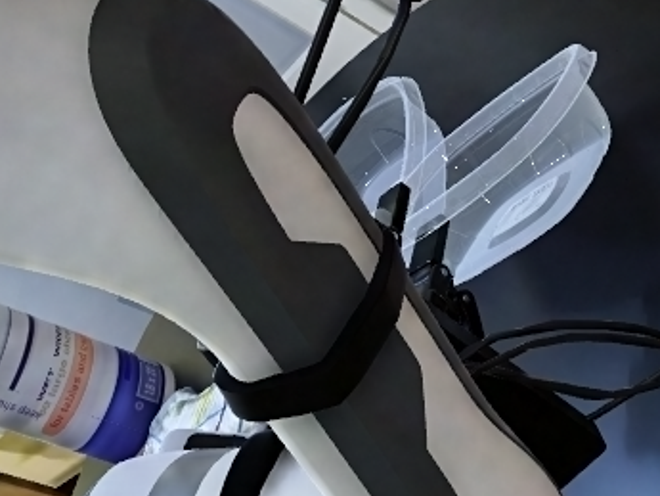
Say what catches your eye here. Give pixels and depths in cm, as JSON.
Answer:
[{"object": "white canister", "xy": [50, 359], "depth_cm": 103.9}]

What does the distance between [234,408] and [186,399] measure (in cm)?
76.6

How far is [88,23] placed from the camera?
0.808 ft

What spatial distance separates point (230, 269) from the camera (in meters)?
0.255

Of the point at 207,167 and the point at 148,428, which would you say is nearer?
the point at 207,167

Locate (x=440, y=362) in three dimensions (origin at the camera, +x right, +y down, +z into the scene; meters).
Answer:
(0.032, 0.033, 0.314)

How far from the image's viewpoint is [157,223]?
250mm

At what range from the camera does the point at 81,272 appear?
0.258 m

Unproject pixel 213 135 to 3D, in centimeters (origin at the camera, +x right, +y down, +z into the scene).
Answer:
(-2.6, -2.6, 25.0)

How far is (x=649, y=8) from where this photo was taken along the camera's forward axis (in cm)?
72.3

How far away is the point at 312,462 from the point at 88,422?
0.810 metres

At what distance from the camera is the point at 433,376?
1.003 feet

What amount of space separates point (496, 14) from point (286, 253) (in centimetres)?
67.0

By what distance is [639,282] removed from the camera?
2.073 feet

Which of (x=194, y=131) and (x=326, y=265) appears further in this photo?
(x=326, y=265)

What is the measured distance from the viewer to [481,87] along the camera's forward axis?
86.1 centimetres

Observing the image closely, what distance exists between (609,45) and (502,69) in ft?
0.385

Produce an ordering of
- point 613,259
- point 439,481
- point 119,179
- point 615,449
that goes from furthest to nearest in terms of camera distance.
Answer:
point 613,259 → point 615,449 → point 439,481 → point 119,179
